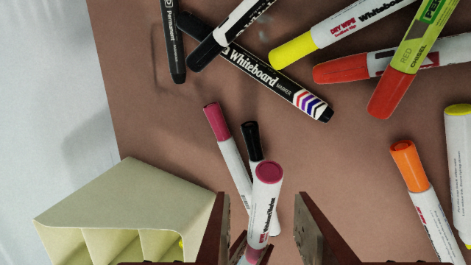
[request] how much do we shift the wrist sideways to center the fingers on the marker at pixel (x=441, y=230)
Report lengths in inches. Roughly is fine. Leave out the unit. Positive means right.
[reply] +5
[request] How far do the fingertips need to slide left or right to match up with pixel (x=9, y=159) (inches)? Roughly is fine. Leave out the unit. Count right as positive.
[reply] -11
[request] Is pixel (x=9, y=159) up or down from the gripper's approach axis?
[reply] down
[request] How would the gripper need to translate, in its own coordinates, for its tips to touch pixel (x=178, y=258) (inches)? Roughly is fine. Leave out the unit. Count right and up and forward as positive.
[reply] (-3, -6, +8)
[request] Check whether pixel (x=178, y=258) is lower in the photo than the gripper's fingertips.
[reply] yes
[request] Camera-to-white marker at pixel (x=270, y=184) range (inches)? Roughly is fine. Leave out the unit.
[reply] 6
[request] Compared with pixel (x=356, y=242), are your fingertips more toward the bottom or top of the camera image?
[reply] top
